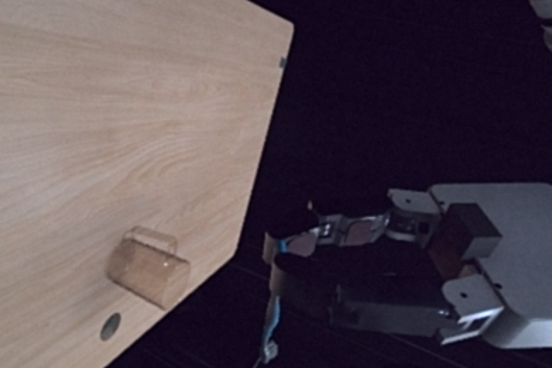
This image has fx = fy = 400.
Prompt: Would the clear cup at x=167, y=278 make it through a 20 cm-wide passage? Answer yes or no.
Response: Yes.

